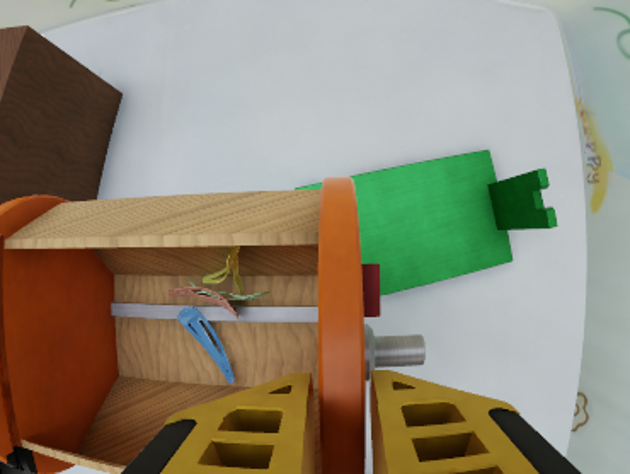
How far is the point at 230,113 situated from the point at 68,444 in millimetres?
300

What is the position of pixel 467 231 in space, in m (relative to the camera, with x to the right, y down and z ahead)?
(0.139, -0.006, 0.333)

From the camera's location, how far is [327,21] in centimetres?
34.4

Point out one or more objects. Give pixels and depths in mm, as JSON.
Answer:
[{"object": "blue hair clip", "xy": [186, 317], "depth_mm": 190}]

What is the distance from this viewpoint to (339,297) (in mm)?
83

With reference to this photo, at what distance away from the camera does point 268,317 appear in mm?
190

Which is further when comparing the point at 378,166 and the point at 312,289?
the point at 378,166

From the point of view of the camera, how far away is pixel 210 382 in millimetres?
192

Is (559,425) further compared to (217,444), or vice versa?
(559,425)

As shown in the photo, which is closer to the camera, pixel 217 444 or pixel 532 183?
pixel 217 444

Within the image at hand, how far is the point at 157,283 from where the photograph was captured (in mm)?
199

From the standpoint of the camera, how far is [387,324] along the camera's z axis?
0.344m

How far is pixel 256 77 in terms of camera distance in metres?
0.346

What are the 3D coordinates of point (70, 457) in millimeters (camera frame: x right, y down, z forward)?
(-93, 81, 107)

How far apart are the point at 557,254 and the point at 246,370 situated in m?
0.325

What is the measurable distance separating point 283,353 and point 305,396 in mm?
123

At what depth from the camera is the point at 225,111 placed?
0.346 m

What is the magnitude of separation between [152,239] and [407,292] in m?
0.272
